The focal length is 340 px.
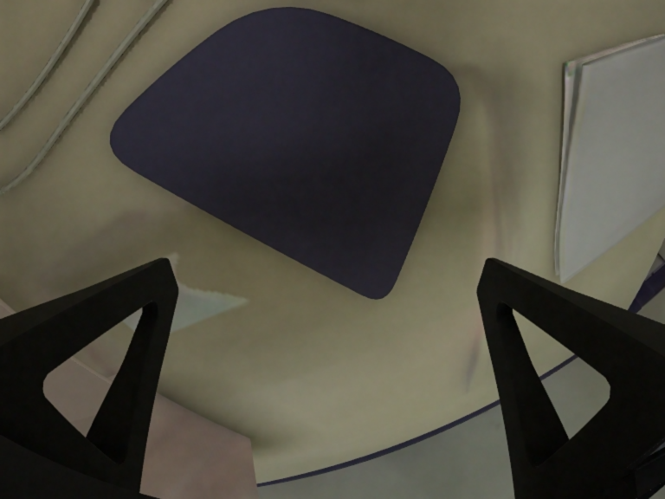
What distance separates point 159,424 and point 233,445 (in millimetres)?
92

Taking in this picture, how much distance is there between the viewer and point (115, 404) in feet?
0.236

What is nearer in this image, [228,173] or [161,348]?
[161,348]

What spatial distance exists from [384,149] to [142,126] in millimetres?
90

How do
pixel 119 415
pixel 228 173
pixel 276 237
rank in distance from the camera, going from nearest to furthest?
pixel 119 415 → pixel 228 173 → pixel 276 237

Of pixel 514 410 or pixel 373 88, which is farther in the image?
pixel 373 88

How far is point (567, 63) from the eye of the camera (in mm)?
112

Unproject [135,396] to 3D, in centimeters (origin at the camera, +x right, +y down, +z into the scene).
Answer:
(-5.3, 4.0, 7.4)

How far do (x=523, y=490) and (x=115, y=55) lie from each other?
0.175 m

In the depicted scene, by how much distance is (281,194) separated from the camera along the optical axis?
0.128 meters

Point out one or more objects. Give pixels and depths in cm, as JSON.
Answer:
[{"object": "white cable", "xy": [96, 81], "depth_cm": 8.1}]

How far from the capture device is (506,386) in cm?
8.0

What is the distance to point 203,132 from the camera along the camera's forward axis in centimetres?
10.5

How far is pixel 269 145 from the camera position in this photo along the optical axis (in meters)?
0.114

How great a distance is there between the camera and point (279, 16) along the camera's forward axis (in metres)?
0.086

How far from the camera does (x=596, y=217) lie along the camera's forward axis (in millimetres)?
182

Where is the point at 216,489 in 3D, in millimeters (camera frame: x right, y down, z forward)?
(-89, 186, 202)
